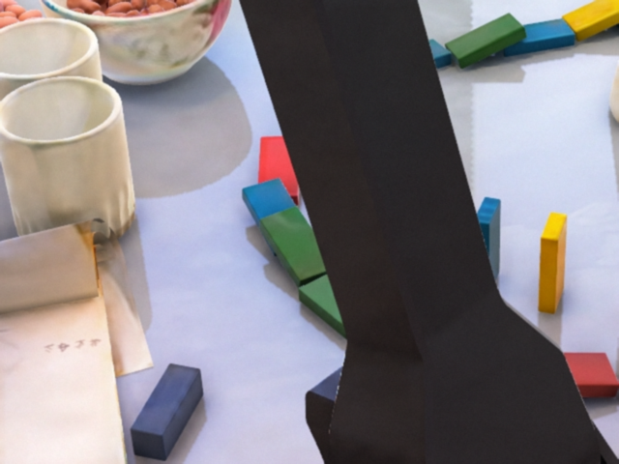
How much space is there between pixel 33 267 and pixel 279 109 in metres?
0.327

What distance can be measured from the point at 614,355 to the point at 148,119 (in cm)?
32.0

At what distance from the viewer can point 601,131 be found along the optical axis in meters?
0.876

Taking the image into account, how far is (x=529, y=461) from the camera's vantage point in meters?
0.502

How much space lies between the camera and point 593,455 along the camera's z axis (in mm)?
522

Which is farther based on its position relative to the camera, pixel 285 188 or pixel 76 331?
pixel 285 188

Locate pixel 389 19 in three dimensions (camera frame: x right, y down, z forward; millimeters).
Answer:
(23, -60, 455)

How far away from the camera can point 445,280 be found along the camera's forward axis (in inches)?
18.95

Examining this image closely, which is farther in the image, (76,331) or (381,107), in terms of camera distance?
(76,331)

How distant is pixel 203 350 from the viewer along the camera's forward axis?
0.745 metres

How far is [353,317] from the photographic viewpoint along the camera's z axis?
0.495 metres

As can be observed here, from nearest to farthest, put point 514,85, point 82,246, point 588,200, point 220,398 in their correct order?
point 220,398 → point 82,246 → point 588,200 → point 514,85

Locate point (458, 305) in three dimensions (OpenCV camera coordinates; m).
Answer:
(0.046, 0.023, 0.487)

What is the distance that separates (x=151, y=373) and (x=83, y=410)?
1.61 inches

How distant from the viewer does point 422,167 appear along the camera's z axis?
470mm

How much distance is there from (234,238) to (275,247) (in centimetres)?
3.5

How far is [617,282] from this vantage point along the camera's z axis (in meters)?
0.769

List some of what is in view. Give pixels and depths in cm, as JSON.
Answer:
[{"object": "dark block", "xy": [184, 385], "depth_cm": 70.2}, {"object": "green block", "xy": [464, 46], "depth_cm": 93.9}, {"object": "blue block", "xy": [544, 35], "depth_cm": 94.9}, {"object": "upright yellow block", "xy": [546, 280], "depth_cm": 74.1}]
